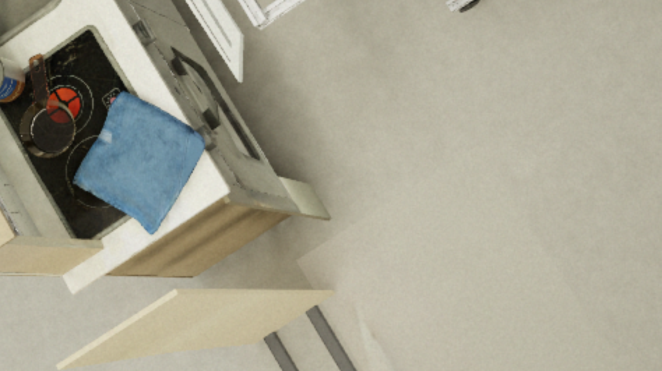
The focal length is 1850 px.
> Tell me if the blue towel near column 138, row 179 would slide into a 0.21 m opening without touching the sides.
Yes.
> What's the range from the camera to the pan near column 45, row 123 (m)? Just the number.
2.74
